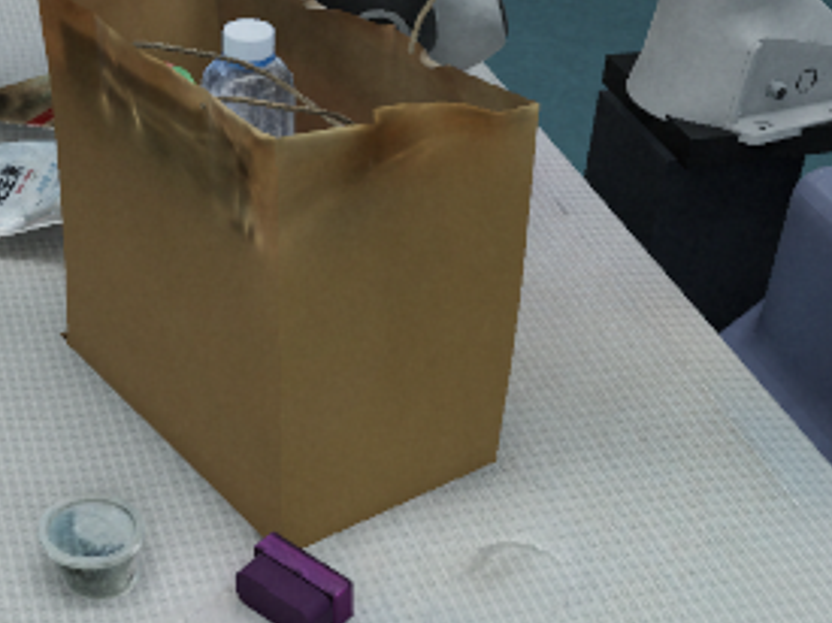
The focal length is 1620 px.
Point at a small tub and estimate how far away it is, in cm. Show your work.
Pixel: (125, 576)
Opposite edges: (66, 583), (142, 572)
Span in the image = sqrt((142 - 66)^2 + (583 - 572)^2) = 77 px
True span ≈ 4.4 cm
Depth = focal length * true span / span in the image = 1620 * 4.4 / 77 = 92.6 cm
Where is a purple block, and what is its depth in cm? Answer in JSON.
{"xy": [282, 576], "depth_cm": 91.8}
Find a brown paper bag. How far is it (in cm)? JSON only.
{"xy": [222, 270], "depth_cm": 91.6}
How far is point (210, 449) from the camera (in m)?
1.005
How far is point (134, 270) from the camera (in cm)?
100.7
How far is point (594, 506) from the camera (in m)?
1.025
